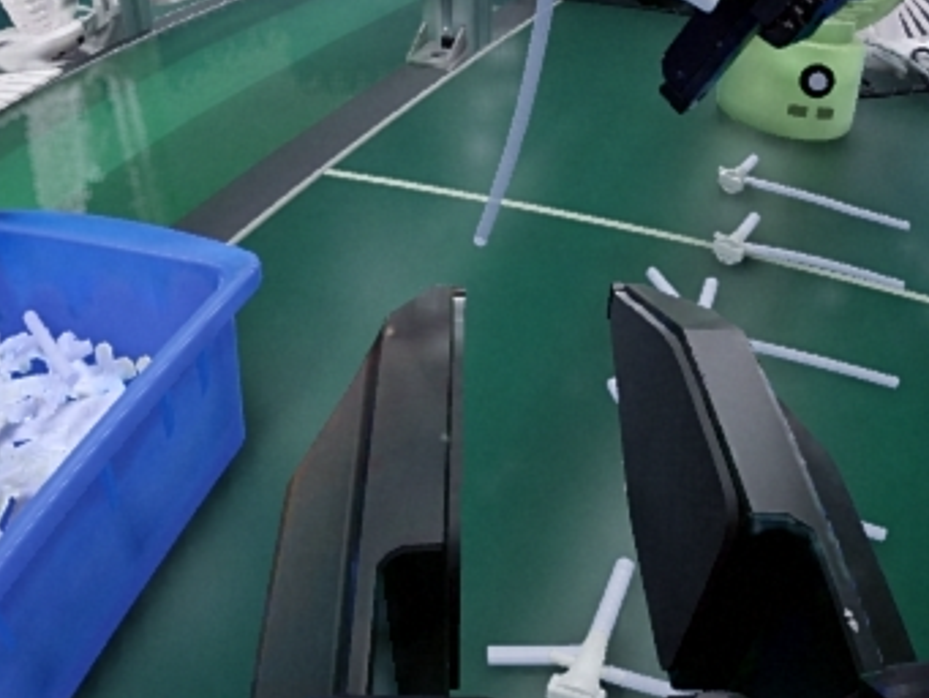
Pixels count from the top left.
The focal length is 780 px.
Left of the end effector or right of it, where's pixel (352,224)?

left

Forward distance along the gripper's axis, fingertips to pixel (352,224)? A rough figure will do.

9in

